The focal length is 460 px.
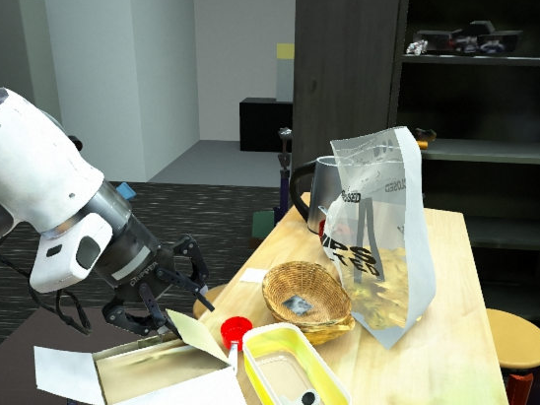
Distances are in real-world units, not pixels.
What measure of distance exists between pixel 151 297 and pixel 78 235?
134 mm

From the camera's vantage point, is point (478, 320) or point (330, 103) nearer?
point (478, 320)

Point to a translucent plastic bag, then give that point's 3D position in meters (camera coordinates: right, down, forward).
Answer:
(377,201), at (0.197, -0.002, 0.842)

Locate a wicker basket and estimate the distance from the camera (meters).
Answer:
(327, 300), 0.972 meters

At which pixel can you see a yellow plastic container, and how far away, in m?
(286, 347), 0.850 m

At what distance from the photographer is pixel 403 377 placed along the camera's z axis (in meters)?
0.807

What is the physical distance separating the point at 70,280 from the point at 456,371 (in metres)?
0.688

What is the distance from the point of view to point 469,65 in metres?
2.093

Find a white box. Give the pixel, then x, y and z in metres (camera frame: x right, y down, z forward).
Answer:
[206,400], at (-0.077, 0.240, 0.558)

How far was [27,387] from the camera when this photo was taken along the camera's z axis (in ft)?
7.098

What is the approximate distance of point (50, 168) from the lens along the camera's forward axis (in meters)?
0.449

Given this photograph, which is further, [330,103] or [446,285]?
[330,103]

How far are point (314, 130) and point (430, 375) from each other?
4.174 ft

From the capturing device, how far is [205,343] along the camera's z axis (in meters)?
0.608

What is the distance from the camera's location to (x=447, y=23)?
204.9 centimetres

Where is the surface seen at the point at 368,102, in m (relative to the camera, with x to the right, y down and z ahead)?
(0.394, -0.399, 1.865)

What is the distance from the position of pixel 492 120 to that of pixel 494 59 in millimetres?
468

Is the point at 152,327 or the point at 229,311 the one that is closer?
the point at 152,327

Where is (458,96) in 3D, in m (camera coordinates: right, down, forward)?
(0.875, -0.493, 2.139)

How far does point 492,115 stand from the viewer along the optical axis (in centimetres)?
214.9

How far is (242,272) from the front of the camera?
3.878 ft

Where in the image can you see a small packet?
[299,307]
